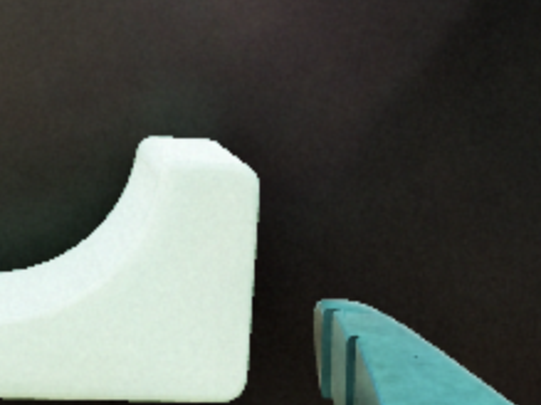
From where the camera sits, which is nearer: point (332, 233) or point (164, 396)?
point (164, 396)

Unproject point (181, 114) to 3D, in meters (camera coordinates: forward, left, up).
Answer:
(0.198, 0.012, 0.012)

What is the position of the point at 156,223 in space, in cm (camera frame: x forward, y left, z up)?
(17.1, 1.3, -0.2)

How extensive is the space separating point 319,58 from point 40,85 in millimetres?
38

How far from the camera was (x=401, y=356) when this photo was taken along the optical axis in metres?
0.159

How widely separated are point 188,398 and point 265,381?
32 millimetres

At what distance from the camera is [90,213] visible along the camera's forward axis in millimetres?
198

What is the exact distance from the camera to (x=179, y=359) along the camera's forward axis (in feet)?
0.570

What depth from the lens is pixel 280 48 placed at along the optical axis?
199 millimetres

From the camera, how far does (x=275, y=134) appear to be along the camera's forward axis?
0.201m

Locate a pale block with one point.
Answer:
[166,230]

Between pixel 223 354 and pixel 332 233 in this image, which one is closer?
pixel 223 354

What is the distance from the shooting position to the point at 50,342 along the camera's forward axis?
17.1cm

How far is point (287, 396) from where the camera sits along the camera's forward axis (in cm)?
20.7

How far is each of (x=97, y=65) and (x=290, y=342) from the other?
4.7cm

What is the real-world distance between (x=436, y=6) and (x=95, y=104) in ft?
0.159

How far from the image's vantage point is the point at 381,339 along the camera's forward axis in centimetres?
16.3
